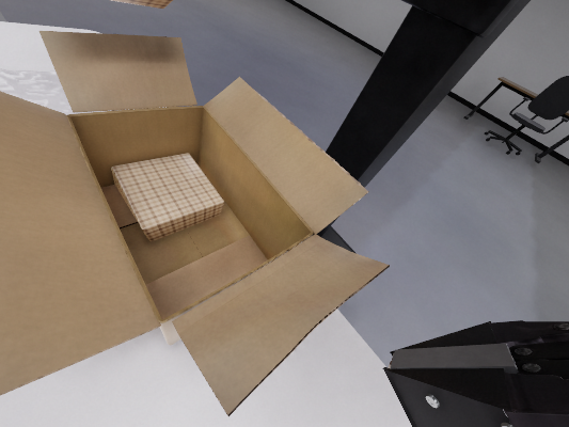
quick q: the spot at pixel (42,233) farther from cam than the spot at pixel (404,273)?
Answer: nope
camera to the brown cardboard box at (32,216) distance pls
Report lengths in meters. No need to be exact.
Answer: about 0.11 m
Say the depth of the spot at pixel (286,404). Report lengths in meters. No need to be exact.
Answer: about 0.21 m
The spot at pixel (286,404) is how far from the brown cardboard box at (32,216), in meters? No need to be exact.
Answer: about 0.24 m
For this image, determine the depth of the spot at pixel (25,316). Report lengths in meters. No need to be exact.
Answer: about 0.08 m
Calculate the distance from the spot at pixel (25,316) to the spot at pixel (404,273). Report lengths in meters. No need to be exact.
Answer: about 1.73 m
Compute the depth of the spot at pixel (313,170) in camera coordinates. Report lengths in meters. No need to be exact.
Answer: about 0.23 m
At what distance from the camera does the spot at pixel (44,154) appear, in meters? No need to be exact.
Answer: about 0.14 m
